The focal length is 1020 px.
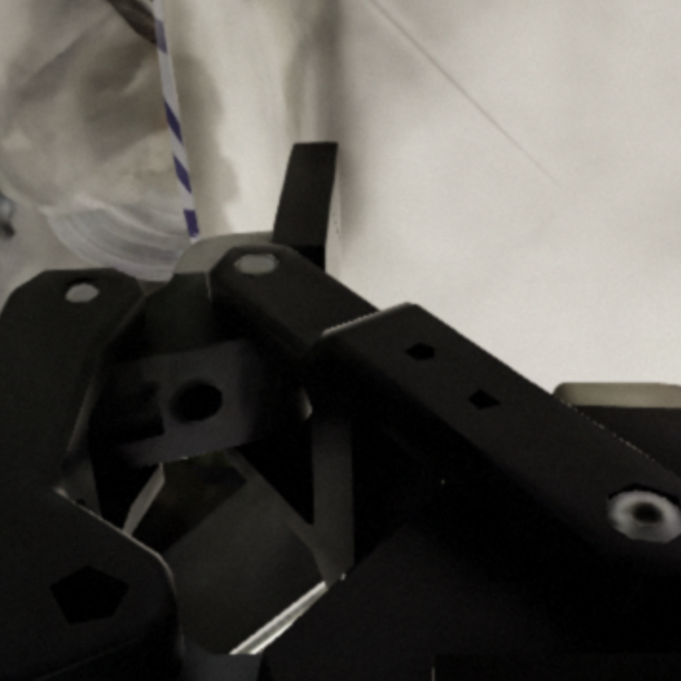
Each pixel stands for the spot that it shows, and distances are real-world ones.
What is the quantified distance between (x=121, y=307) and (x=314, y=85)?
0.064 meters

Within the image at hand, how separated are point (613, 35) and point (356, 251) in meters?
0.052

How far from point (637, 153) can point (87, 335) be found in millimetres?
89

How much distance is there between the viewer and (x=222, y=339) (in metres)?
0.116

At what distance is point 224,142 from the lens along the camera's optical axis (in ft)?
0.628

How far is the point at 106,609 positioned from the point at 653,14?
0.109 m

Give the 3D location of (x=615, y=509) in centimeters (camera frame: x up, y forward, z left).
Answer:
(-1.3, 7.6, -2.0)

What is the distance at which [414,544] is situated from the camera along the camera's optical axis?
0.279 feet

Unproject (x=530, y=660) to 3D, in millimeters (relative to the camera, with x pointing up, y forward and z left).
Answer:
(-21, 69, -13)

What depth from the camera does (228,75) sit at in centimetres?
18.4

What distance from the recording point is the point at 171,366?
115 mm

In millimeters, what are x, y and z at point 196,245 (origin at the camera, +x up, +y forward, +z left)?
(12, 133, 18)

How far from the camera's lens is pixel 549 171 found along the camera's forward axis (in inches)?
6.11

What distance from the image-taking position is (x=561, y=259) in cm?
16.3

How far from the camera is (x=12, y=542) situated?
0.082 m

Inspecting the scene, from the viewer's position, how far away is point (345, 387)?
97 mm
